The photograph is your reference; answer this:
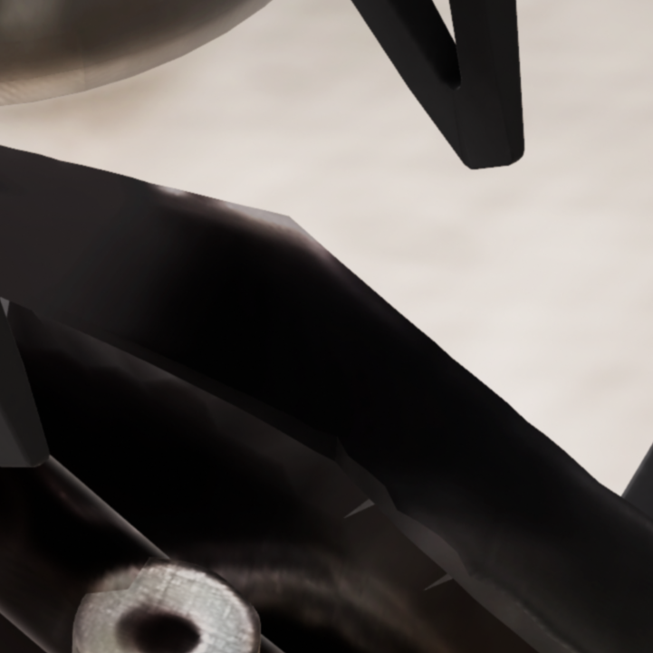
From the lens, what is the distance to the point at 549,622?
0.71m

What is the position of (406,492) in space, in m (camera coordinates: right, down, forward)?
(0.016, 0.033, 0.719)

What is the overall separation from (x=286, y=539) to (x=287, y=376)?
50 millimetres

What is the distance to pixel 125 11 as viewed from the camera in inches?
76.69

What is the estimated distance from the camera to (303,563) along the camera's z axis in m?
0.76

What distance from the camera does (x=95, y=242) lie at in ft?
2.37

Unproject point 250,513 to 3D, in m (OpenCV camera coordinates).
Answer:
(-0.016, 0.039, 0.761)

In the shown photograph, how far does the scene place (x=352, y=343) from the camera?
732 mm

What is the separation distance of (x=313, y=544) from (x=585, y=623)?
0.239ft

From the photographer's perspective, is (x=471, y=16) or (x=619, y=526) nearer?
(x=471, y=16)

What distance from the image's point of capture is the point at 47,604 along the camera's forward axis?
68.1 cm

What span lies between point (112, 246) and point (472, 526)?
0.298 feet

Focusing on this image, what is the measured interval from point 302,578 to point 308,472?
0.03 metres

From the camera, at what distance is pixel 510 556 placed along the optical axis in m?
0.72

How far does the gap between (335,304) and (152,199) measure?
43mm

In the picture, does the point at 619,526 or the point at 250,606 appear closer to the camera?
the point at 250,606

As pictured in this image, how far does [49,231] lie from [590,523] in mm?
123

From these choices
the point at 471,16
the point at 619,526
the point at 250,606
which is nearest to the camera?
the point at 471,16

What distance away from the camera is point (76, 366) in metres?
0.77

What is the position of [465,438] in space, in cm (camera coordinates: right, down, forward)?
(2.8, 2.3, 72.7)

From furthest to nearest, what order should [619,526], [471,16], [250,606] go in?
[619,526]
[250,606]
[471,16]

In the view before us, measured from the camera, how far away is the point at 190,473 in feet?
2.50
